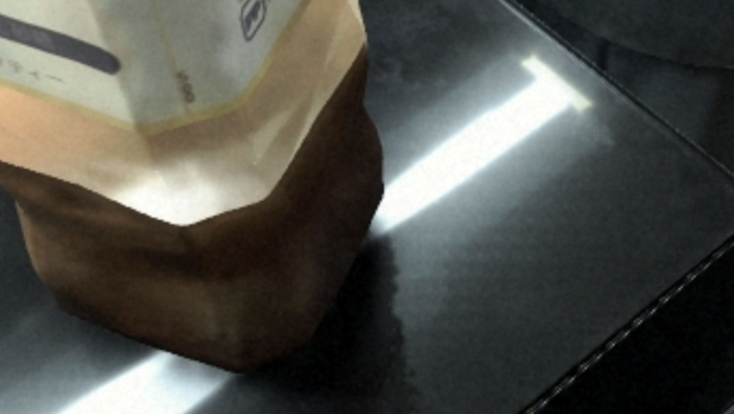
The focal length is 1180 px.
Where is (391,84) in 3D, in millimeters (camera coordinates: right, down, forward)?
(6, -28, 272)

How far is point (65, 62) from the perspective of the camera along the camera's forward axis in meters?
0.157

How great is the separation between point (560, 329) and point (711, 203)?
0.045 meters

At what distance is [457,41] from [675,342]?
9.1 centimetres

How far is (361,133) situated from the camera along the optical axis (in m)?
0.221

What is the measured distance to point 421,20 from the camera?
11.13 inches

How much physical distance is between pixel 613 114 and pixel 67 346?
0.412 feet

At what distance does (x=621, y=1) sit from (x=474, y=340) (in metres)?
0.221

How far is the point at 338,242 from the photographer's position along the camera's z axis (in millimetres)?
224

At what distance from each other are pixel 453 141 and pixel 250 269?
0.074 meters

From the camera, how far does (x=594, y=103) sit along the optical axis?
264 millimetres

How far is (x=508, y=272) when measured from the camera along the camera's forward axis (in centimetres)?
24.1

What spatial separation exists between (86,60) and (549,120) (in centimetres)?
13.2

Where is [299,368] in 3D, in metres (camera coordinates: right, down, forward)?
(-0.013, 0.031, 0.233)

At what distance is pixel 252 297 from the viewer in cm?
20.7

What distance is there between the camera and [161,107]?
0.524 ft

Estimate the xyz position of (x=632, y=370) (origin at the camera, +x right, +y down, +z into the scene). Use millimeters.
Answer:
(51, 32, 225)

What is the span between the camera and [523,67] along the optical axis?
272 millimetres
